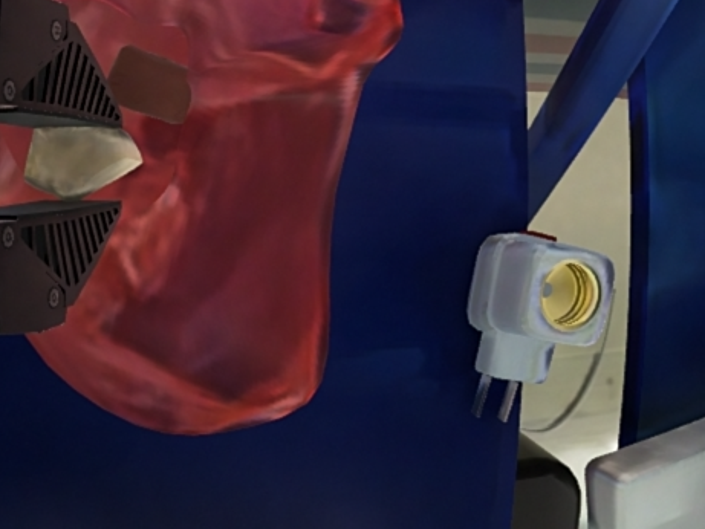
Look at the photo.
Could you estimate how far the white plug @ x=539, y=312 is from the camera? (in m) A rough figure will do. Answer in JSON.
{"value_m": 0.24}
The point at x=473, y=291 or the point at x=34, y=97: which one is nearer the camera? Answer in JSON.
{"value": "point at x=34, y=97"}
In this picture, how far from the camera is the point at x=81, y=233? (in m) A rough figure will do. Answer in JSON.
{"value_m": 0.17}
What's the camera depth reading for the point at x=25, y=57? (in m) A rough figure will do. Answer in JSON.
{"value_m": 0.13}
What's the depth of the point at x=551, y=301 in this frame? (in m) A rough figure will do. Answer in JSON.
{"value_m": 0.26}
